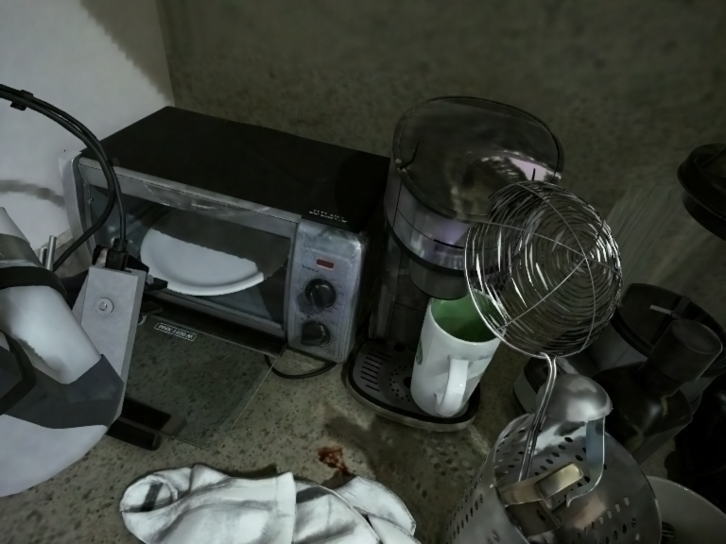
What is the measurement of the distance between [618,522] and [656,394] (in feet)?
0.363

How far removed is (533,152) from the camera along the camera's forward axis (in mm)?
403

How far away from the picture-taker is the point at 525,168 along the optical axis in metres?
0.383

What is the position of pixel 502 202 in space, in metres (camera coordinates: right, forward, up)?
(0.113, 0.350, 0.056)

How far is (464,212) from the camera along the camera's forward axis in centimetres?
34.2

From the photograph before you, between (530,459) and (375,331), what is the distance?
0.284 metres

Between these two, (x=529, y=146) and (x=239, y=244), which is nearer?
(x=529, y=146)

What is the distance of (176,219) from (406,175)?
0.462 metres

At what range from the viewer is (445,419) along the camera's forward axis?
0.524m

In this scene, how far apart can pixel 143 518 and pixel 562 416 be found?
393 mm

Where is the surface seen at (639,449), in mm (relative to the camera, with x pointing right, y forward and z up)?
(226, 355, -145)

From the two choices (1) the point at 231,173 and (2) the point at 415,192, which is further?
(1) the point at 231,173

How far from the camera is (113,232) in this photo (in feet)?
1.970

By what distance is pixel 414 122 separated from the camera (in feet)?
1.397

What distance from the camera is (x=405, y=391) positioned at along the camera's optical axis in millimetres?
550

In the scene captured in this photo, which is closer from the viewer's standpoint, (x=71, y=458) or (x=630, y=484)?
(x=71, y=458)

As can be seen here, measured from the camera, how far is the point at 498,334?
1.096ft
